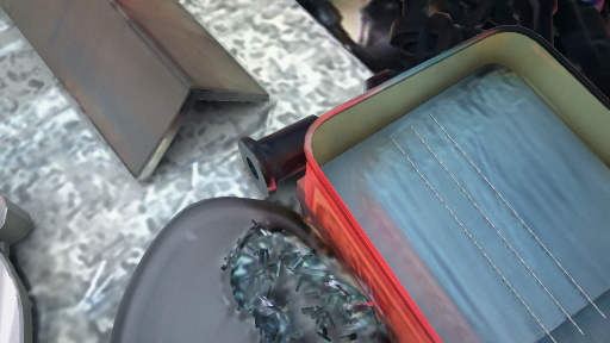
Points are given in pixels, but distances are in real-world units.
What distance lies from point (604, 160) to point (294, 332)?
0.130 meters

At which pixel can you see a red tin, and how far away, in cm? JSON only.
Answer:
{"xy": [564, 81], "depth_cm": 18.4}

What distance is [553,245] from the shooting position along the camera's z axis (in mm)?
174

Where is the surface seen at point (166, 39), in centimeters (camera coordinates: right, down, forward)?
(-5.6, -5.4, 20.2)

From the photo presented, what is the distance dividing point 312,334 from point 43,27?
0.182 meters

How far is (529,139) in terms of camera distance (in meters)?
0.190

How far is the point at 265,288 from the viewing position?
0.564 ft

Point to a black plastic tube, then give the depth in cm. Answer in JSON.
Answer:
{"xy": [269, 162], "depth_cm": 18.8}

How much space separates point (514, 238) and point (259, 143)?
0.326 ft

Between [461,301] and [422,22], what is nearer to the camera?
[461,301]

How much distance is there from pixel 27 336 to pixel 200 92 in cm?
10.4

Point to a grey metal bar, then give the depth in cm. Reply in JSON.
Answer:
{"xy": [172, 66], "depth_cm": 18.8}

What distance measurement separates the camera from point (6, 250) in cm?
18.4

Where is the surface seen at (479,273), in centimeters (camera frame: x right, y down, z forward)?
(6.1, 3.5, 17.3)

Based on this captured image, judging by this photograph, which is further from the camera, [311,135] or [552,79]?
[552,79]

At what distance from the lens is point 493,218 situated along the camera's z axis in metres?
0.180

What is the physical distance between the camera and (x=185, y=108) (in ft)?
0.618

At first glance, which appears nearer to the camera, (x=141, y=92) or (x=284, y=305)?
(x=284, y=305)

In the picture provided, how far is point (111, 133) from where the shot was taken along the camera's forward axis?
21.0cm

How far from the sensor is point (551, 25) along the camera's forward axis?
0.708 feet
